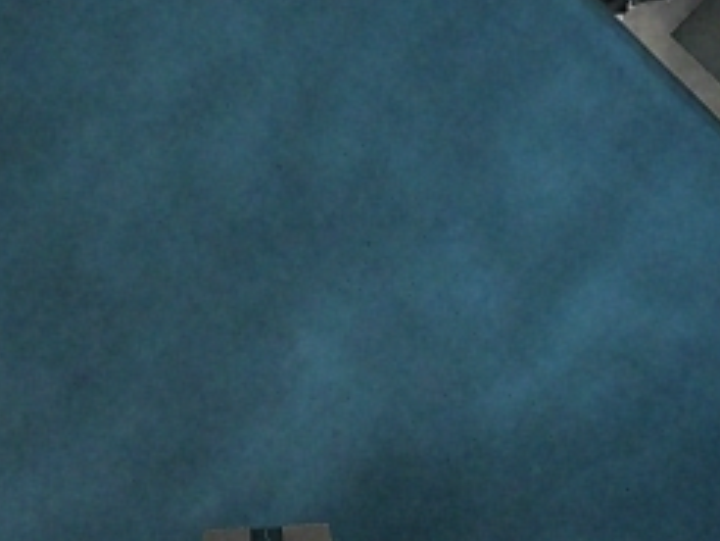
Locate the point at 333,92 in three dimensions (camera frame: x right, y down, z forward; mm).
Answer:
(-3, -22, 179)

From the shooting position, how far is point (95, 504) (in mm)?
188

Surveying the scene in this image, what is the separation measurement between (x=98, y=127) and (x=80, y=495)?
49 mm

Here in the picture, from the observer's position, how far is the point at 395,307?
184mm

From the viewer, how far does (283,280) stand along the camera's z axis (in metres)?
0.183

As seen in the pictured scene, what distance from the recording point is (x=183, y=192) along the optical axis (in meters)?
0.181

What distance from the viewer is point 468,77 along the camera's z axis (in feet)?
0.588

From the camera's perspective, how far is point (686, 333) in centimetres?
18.5

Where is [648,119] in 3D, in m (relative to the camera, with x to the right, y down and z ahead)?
(0.036, -0.019, 0.181)

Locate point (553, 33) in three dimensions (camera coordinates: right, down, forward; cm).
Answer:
(2.4, -2.9, 17.9)

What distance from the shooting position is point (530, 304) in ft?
0.605

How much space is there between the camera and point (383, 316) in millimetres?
184

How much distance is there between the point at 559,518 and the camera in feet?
0.621
